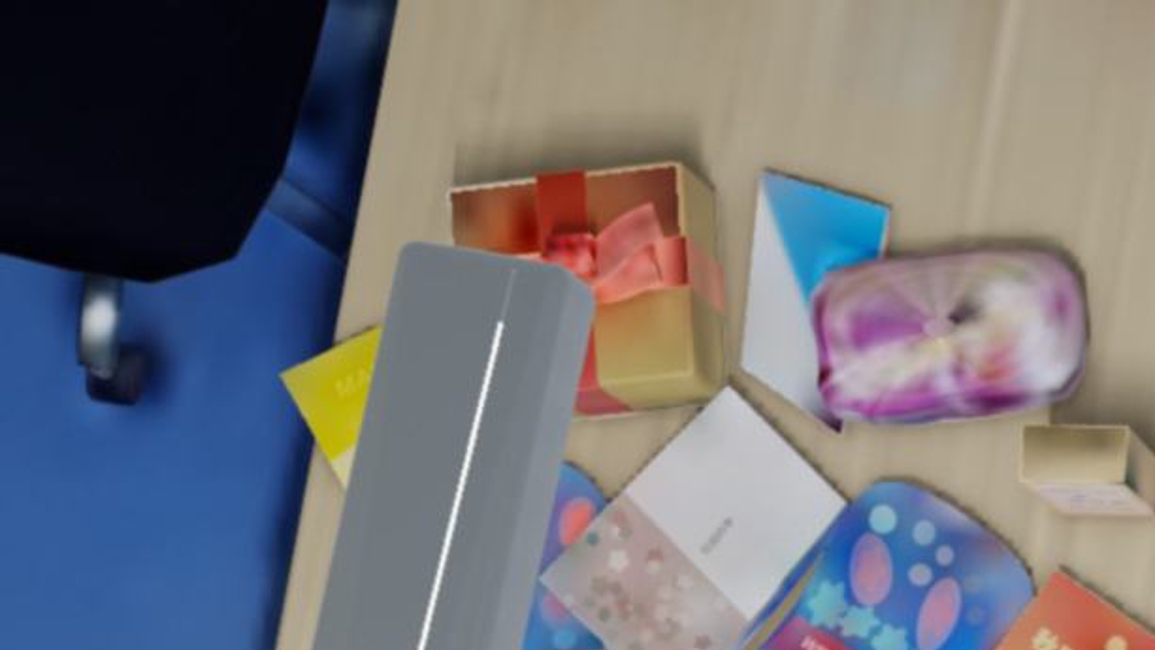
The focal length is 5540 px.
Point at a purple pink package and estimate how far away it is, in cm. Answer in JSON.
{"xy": [967, 334], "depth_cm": 445.0}
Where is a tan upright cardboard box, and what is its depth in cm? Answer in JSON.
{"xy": [1093, 466], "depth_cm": 430.1}
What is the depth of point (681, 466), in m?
4.512
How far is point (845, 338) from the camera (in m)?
4.471
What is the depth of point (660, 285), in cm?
444.8
